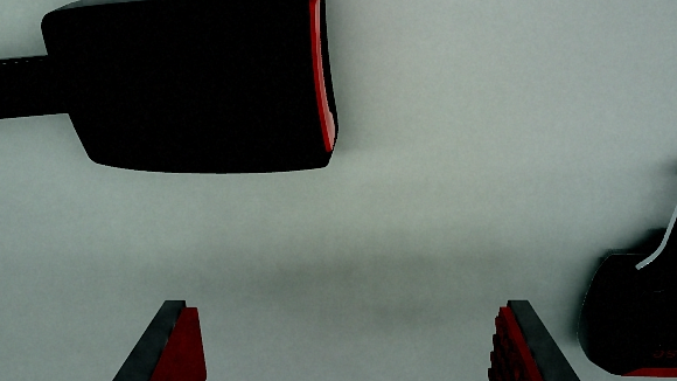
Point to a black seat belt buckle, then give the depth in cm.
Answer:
(222,108), 13.9 cm

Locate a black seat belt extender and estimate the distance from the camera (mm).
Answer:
(663, 288), 180 mm

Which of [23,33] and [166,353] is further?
[23,33]

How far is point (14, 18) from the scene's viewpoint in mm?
160

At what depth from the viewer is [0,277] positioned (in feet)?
0.690

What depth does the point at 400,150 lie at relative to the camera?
0.181m

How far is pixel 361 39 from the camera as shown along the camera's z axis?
162mm

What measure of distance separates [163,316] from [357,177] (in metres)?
0.088

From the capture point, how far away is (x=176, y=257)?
0.205m

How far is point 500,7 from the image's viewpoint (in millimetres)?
157

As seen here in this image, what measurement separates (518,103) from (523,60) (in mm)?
14

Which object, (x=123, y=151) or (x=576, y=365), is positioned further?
(x=576, y=365)

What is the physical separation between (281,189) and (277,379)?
0.322 feet

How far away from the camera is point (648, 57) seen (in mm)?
164

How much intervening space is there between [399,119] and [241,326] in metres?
0.111

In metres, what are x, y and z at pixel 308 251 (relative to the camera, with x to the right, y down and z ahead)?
(-0.011, 0.023, 0.203)

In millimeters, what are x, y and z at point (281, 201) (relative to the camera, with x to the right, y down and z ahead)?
(-20, 4, 192)

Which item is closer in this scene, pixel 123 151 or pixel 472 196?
pixel 123 151

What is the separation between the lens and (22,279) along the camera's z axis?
211mm
